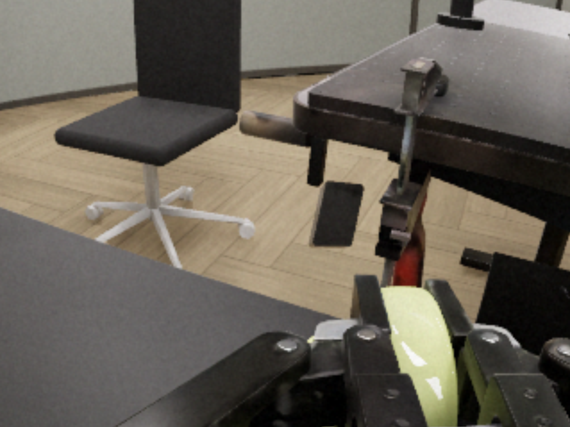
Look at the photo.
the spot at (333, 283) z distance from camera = 174.4 centimeters
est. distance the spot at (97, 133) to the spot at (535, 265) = 127.4 centimeters
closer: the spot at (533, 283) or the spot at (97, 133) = the spot at (533, 283)
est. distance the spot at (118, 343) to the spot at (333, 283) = 142.4 centimeters
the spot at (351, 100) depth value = 37.7 centimeters
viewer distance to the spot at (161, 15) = 179.7 centimeters
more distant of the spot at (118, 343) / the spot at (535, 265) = the spot at (535, 265)
